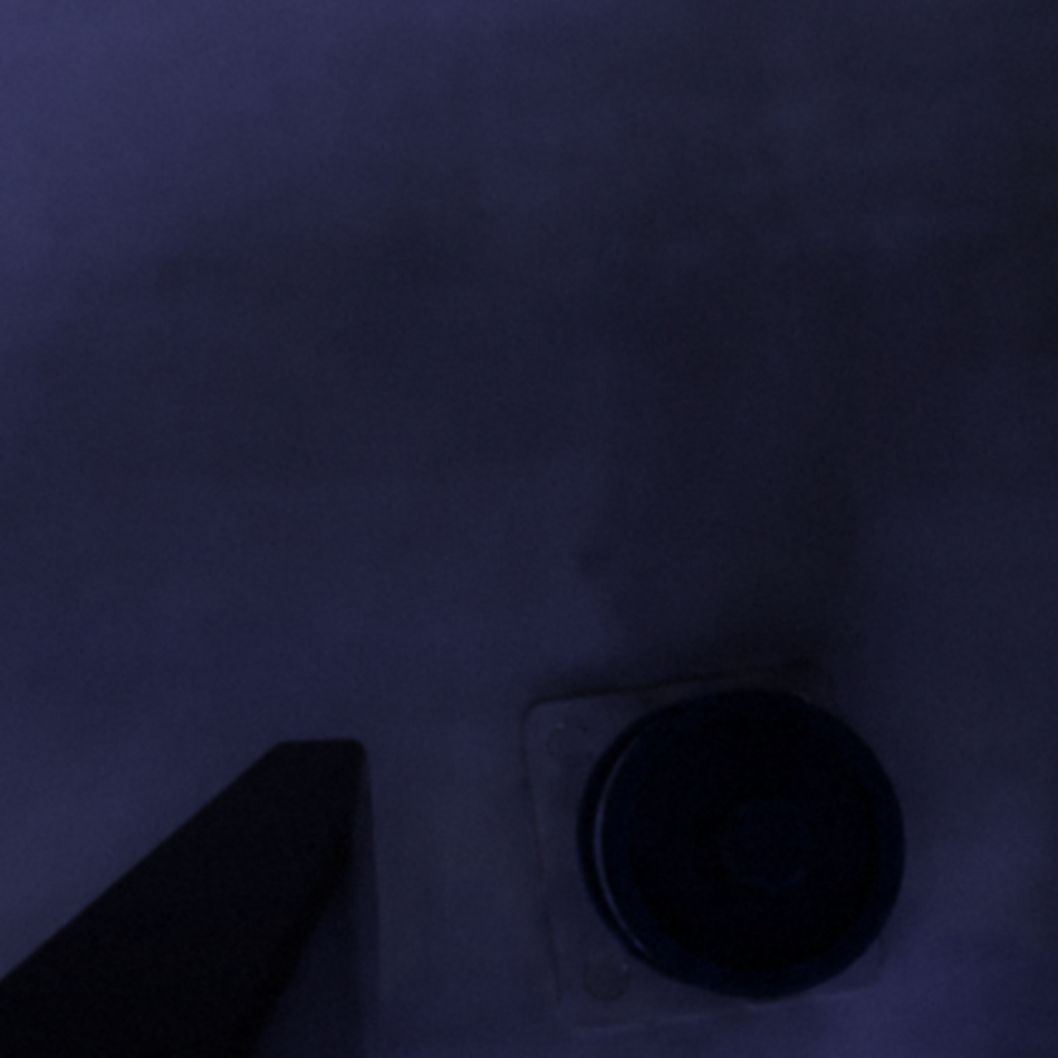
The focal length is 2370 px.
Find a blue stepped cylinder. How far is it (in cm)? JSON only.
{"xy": [718, 852], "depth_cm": 10.5}
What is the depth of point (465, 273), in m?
0.139
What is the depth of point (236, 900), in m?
0.086
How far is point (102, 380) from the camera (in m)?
0.138
